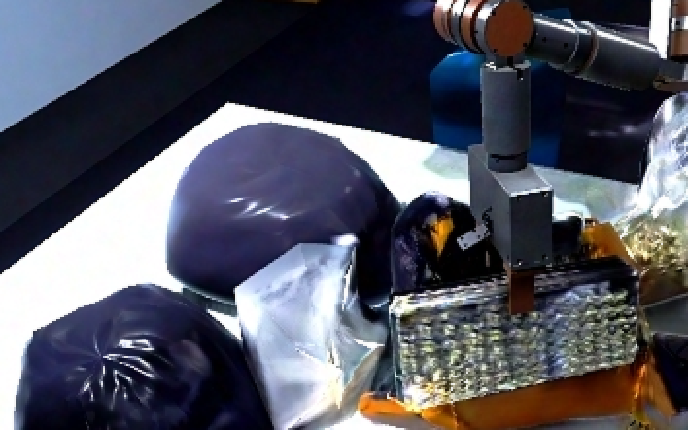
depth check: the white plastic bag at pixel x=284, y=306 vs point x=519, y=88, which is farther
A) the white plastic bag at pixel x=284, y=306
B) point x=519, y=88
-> A
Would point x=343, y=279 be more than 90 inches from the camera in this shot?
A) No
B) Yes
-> A
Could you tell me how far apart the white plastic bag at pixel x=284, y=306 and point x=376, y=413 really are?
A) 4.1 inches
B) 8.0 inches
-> B
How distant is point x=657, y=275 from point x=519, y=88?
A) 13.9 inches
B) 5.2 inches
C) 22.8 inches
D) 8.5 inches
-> C
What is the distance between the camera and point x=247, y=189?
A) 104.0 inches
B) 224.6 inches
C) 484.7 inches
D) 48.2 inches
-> D
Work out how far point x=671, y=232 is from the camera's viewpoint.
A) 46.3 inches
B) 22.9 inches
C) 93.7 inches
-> A
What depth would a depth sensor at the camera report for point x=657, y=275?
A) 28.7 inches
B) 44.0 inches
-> B
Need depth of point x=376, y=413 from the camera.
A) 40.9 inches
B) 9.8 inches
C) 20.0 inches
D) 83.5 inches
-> A
